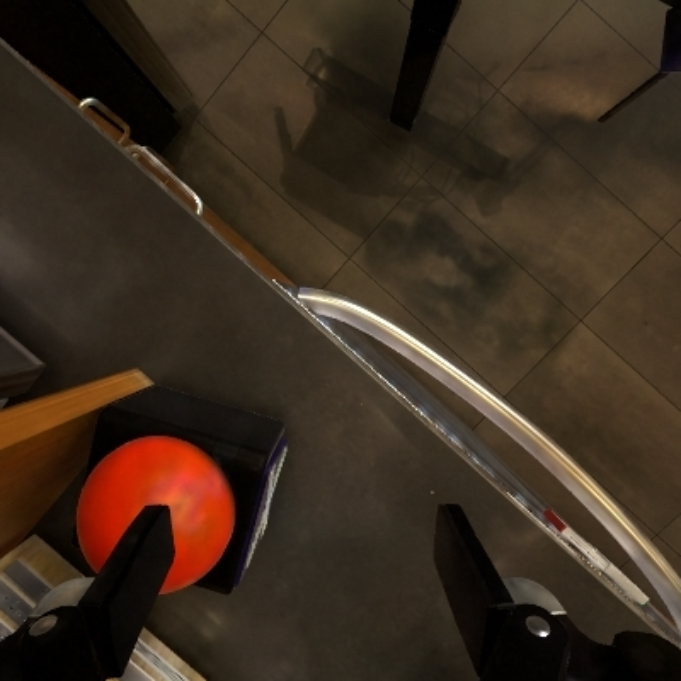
### Is the separation between the drawer at (172,179) and the tool tip below 23in? (Y/N)
Y

### fingertips to the magnet sign at (547,515), full move in tool frame pls
A rough figure will do.
right by 9in, down by 6in, forward by 8in

### Work out how far left or right the surface at (554,542) is from the claw. A rough figure will do.
right by 7in

### How far is the surface at (303,654) from the end of the gripper fingers? A rough figure will do.
around 11in

### How much reach is still needed along the approach axis to get level with the surface at (554,542)? A rough figure will do.
around 5in

### In the gripper frame, how far must I translate up or down so I'm aligned with the surface at (554,542)? A rough figure will do.
down by 5in

